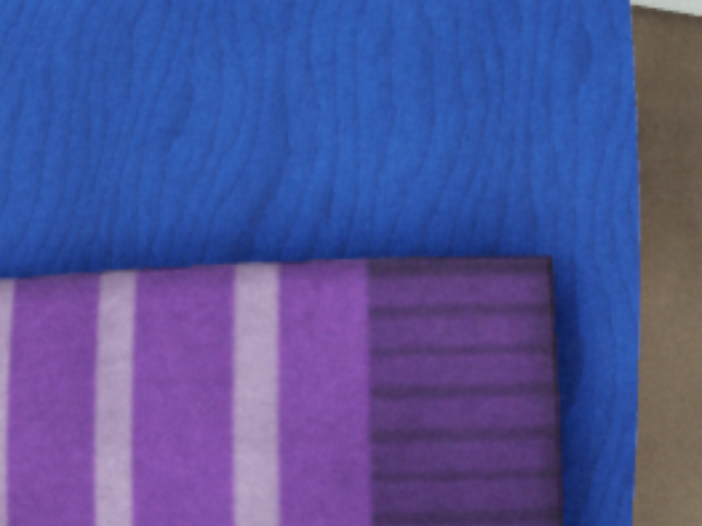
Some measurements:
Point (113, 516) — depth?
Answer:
It's 0.124 m away.
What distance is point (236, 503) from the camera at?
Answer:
About 0.123 m from the camera.
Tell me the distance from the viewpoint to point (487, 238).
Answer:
Maybe 0.140 m.
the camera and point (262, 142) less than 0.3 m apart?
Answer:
Yes.
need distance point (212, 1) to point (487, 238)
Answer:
Just about 0.079 m.
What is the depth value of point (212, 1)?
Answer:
0.160 m, roughly.
